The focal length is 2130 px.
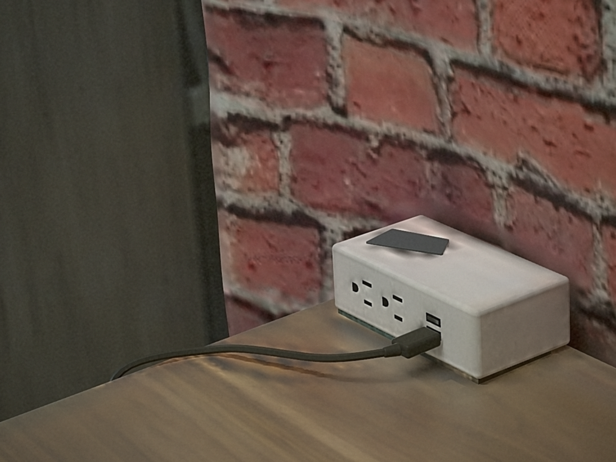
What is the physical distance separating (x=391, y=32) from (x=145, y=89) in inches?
55.06

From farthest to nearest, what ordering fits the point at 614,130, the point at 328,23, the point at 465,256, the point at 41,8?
the point at 41,8, the point at 328,23, the point at 465,256, the point at 614,130

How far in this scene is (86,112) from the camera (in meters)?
2.65

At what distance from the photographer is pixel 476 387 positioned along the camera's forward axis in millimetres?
1219

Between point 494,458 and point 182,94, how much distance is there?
1642 millimetres

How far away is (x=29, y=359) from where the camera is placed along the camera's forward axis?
2705mm

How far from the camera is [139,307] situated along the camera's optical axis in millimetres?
2788

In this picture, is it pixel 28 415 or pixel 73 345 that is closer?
pixel 28 415

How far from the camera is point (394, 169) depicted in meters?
1.37

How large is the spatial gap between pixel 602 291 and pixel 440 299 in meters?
0.10

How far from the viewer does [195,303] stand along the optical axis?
9.330ft

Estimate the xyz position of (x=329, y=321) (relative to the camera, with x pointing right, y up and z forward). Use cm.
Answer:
(1.4, -5.6, 131.3)

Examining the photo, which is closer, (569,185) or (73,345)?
(569,185)

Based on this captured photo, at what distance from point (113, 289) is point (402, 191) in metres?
1.42

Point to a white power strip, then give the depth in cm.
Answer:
(448, 268), 126.1 cm

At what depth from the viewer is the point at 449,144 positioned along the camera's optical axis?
1322mm

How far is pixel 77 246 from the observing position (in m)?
2.70

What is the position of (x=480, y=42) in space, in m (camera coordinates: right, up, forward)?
(0.101, 0.111, 1.246)
